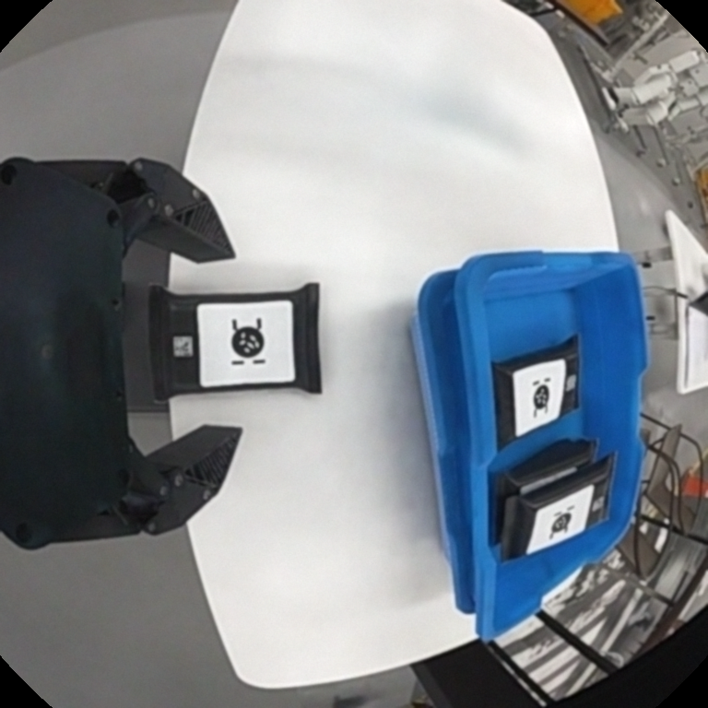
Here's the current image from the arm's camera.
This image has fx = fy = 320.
1. please estimate depth for the blue bin at pixel (x=426, y=327)
In inches, please. No need to be exact.
The blue bin at pixel (x=426, y=327) is at a depth of 8 inches.
2. How far does the chair at pixel (x=679, y=504) lie from the point of view of this shot (inches)? No need to be exact.
Relative to the camera, the chair at pixel (x=679, y=504) sits at a depth of 33 inches.
3. Is the black packet at pixel (x=230, y=348) farther from the camera than pixel (x=246, y=536)?
No
